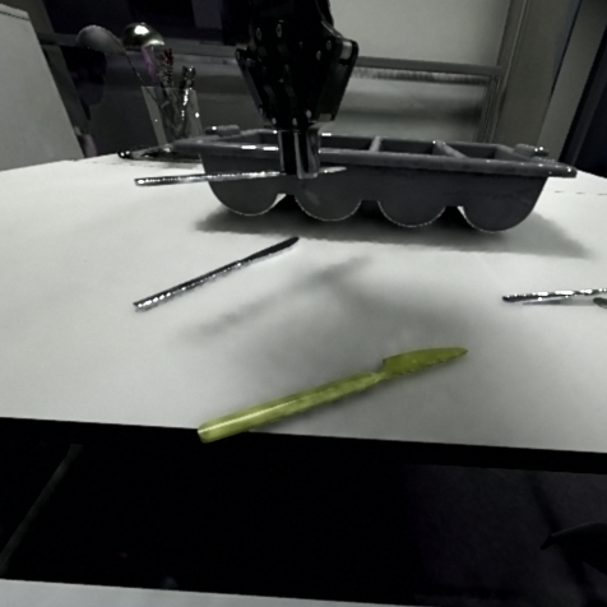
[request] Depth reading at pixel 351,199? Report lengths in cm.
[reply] approximately 46.0 cm
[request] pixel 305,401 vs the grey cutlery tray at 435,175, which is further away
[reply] the grey cutlery tray at 435,175
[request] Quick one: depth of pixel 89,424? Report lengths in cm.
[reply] approximately 19.8 cm
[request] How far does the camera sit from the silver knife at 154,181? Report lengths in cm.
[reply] approximately 25.3 cm
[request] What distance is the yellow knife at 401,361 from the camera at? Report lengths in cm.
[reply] approximately 20.6 cm
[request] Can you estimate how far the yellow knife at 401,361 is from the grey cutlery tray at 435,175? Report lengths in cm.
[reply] approximately 31.8 cm
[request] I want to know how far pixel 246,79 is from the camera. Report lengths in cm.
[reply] approximately 32.3 cm
